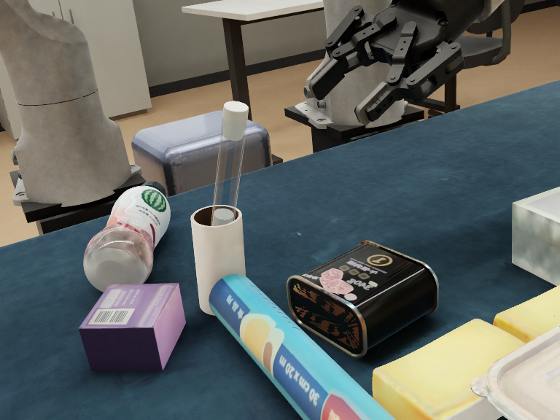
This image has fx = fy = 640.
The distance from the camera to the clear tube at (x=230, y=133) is 521mm.
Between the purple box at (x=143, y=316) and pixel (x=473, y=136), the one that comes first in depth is the purple box at (x=143, y=316).
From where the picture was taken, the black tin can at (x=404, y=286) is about 539mm away.
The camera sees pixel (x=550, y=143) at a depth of 946mm.
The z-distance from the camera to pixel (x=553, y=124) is 1023mm.
